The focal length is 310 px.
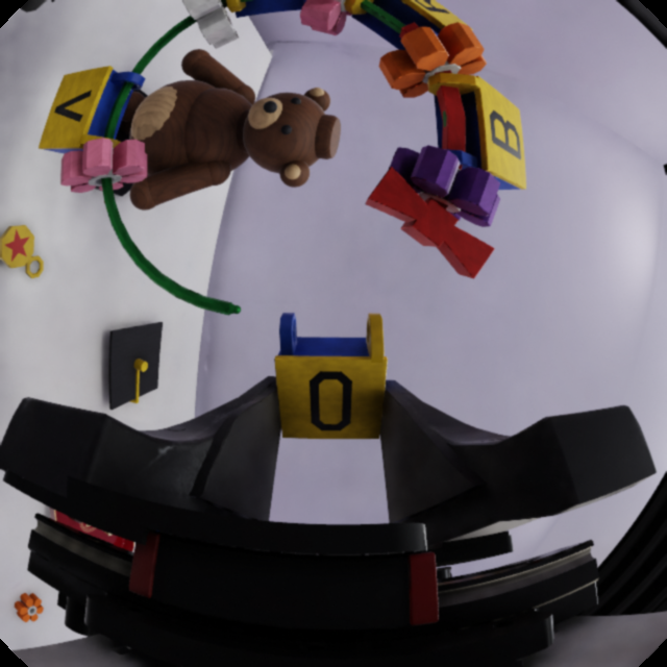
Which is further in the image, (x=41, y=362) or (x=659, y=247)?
(x=659, y=247)

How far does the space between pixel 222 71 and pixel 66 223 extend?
0.683ft

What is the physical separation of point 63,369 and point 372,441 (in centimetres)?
52.8

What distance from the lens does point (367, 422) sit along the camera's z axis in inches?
5.04

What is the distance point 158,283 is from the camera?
118 mm

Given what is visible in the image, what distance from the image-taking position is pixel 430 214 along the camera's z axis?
9.5 centimetres

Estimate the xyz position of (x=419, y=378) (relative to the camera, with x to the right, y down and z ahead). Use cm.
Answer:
(15.6, 8.2, 54.6)

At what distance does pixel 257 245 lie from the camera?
540mm

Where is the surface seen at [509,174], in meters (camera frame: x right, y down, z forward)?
(0.075, -0.068, 0.106)

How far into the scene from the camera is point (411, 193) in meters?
0.093

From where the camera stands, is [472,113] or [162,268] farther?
[162,268]

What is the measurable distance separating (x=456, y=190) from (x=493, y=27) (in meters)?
0.530

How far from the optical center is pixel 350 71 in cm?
45.1

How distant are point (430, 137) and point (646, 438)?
90.7 cm

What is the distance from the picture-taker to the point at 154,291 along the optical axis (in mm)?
397

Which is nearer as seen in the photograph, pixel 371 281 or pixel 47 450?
pixel 47 450

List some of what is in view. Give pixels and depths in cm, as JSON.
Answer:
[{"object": "medal", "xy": [19, 246], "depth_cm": 16.1}, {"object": "lei", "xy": [443, 172], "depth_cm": 8.6}, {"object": "mortarboard", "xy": [141, 360], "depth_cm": 36.0}, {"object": "bear", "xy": [215, 137], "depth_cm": 19.9}, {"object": "pink flower bead", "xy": [109, 158], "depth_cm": 9.3}]

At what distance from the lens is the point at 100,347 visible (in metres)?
0.308
